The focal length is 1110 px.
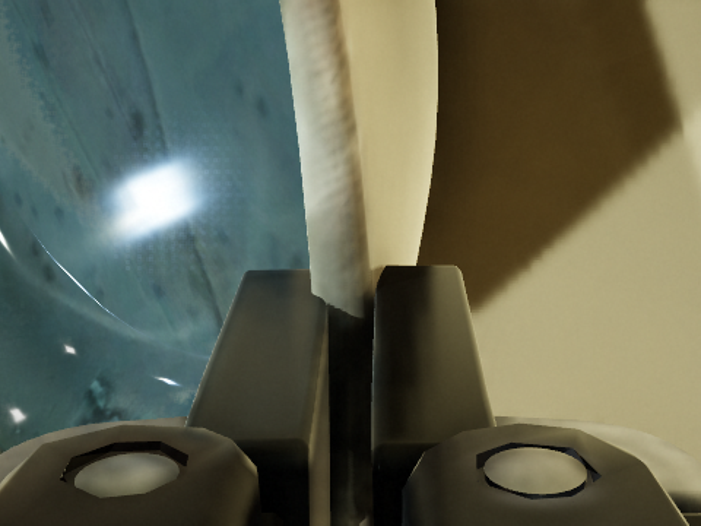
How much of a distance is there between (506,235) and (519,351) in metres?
0.016

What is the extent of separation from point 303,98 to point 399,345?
0.022 m

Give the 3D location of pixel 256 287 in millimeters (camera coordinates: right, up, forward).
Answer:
(-7, -2, 87)

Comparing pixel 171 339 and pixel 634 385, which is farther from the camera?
pixel 171 339

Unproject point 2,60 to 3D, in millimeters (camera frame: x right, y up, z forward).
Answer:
(-62, 36, 199)

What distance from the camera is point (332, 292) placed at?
0.084 m

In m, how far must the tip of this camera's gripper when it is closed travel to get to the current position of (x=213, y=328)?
0.087

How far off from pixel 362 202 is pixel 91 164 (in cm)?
11.4

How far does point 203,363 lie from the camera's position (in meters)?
0.187

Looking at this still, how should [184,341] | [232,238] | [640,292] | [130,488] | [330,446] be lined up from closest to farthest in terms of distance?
[130,488]
[330,446]
[640,292]
[232,238]
[184,341]

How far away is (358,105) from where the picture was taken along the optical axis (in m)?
0.086

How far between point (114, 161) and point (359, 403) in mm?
109

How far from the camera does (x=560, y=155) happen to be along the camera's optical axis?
123 millimetres

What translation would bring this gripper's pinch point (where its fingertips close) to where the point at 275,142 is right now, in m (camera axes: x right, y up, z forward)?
(-0.010, 0.026, 0.051)

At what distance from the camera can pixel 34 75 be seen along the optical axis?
0.630 ft

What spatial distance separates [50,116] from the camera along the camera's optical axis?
0.636ft

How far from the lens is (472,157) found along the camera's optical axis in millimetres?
133

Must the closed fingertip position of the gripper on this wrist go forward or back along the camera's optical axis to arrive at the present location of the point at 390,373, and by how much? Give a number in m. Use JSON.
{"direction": "back", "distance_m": 0.028}

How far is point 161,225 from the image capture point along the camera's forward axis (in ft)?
0.590

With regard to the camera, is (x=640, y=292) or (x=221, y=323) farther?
(x=221, y=323)

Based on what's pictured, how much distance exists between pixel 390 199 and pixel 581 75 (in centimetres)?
3.4

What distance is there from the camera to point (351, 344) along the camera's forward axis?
0.275 ft

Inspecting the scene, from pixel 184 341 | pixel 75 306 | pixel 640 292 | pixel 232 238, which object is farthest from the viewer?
pixel 75 306

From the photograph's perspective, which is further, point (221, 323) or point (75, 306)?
point (75, 306)

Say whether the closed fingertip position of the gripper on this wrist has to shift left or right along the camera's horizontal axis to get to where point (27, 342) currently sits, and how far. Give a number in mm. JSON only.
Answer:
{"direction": "left", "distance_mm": 63}

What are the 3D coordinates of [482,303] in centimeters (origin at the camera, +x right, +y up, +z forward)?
(1.7, -0.5, 14.3)
